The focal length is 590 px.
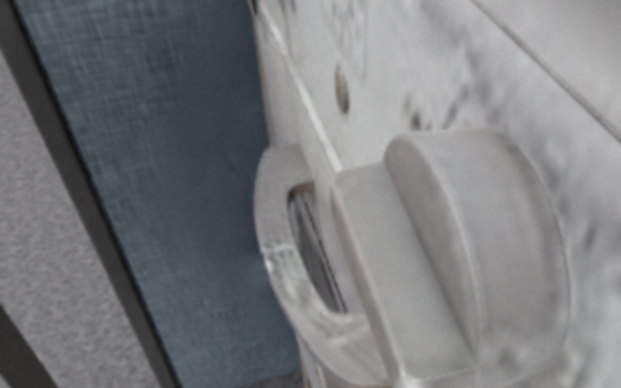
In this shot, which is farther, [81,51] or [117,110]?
[117,110]

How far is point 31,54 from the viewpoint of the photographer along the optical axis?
430mm

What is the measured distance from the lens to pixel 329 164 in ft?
0.672

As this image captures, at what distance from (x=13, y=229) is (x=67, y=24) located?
0.647 meters

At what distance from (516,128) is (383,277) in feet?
0.092

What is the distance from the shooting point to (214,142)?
0.503 m

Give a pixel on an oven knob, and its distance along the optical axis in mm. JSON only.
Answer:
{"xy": [485, 225], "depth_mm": 71}

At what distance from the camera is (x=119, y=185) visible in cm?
50.8

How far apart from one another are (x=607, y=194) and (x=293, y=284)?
0.483 ft

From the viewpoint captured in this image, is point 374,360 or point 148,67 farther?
point 148,67

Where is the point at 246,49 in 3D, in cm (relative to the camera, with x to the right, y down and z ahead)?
(-4.4, -10.5, 46.0)

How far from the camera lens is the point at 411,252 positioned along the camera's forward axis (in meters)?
0.086

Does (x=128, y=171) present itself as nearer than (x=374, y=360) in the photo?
No

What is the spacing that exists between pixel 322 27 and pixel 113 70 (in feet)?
0.974

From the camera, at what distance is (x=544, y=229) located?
7.2cm

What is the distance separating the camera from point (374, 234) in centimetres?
8.9

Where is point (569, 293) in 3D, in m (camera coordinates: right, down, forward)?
(0.034, 0.013, 0.073)

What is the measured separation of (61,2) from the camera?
1.360ft
